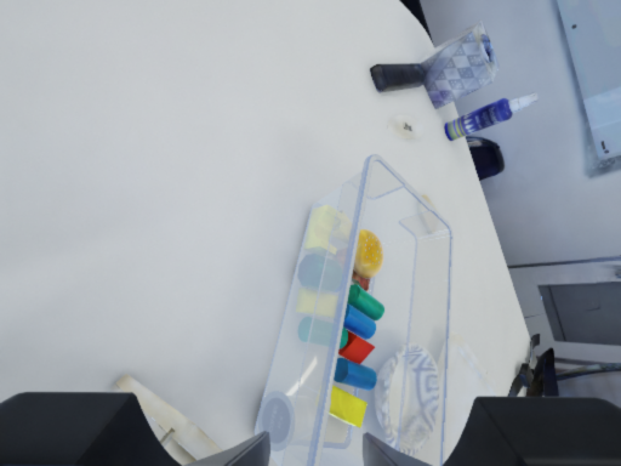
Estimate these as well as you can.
Input: Figure out whether the yellow block at (x=343, y=405) lies left or right of the hand.
a: right
b: left
Output: a
Input: how much the gripper must go left-right, up-down and front-back for touching the spot at (x=79, y=40)?
a: 21 cm to the left, 21 cm down, 19 cm forward
b: 21 cm to the right, 21 cm down, 19 cm forward
c: 21 cm to the left, 21 cm up, 19 cm forward
d: 21 cm to the right, 21 cm up, 19 cm forward
Output: c
Input: Lateral shift needed to align the end effector with the blue cylinder at (x=359, y=374)?
a: 5 cm to the right
b: 5 cm to the left
Output: a
Input: How much more forward travel do the fingers need to be level with the blue cylinder at (x=359, y=374)?
a: 6 cm
b: 21 cm
c: 39 cm
d: 11 cm
Output: b
Input: The spot at (x=63, y=198): lateral and vertical shift needed to align the TCP?
a: 20 cm to the left, 8 cm down
b: 20 cm to the right, 8 cm up
c: 20 cm to the right, 8 cm down
d: 20 cm to the left, 8 cm up
Output: d
Input: In the direction the gripper is pointing, how far off is the yellow block at (x=343, y=405)?
a: 19 cm
b: 13 cm
c: 9 cm
Output: a
Input: Relative to the gripper, is the red block at (x=359, y=348) on the left?
a: Yes
b: No
Output: b
